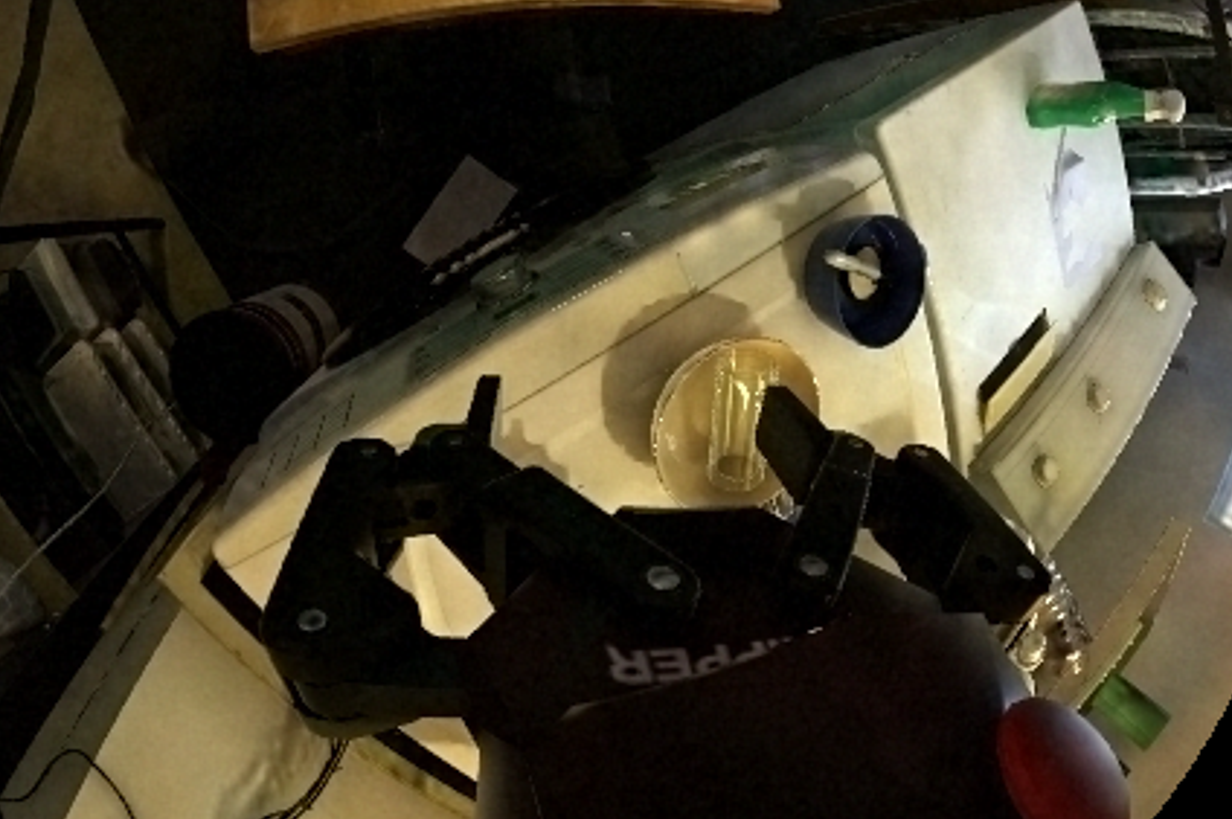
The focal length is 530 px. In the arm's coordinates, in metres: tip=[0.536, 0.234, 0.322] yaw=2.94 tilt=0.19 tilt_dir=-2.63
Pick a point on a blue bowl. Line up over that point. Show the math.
Blue bowl: at (887, 329)
Where the gripper would land: (529, 287)
Offset right in the image ≈ 0.293 m
Offset up in the image ≈ -0.011 m
Image right, in the arm's axes = (cos(yaw), sin(yaw)) = (cos(2.94), sin(2.94)) = (-0.980, 0.200)
Image up, in the arm's axes = (-sin(yaw), cos(yaw)) = (-0.200, -0.980)
Move = offset right × image right + offset up × image up = 0.293 × (-0.980, 0.200) + (-0.011) × (-0.200, -0.980) = (-0.285, 0.069) m
Target = tip + move = (0.536, 0.234) + (-0.285, 0.069) = (0.251, 0.303) m
Distance to move = √((-0.285)² + 0.069²) = 0.293 m
Lined up before the move (within 0.02 m)? 0.293 ≥ 0.02, so no
